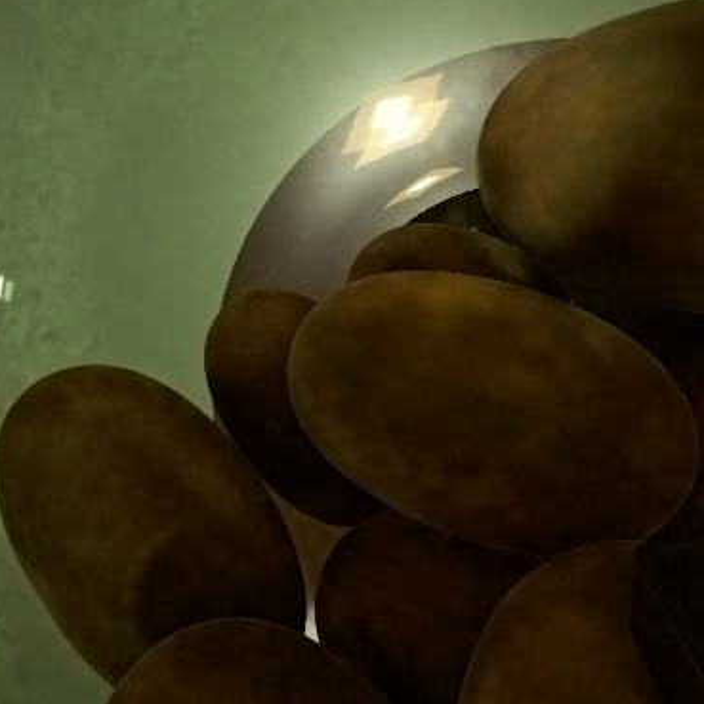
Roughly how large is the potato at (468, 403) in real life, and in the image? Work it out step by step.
Actual span ≈ 7.2 cm
Opposite edges: (292, 345), (694, 479)
Span in the image = √((694 - 292)² + (479 - 345)²) = 424 px
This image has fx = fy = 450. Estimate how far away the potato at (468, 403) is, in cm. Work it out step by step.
Distance from the camera = focal length · actual span / span in the image = 450 · 7.2 / 424 = 7.6 cm
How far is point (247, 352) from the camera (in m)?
0.117
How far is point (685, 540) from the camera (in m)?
0.098
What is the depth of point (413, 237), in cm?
12.5
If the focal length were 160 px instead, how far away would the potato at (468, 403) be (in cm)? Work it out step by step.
Distance from the camera = focal length · actual span / span in the image = 160 · 7.2 / 424 = 2.7 cm
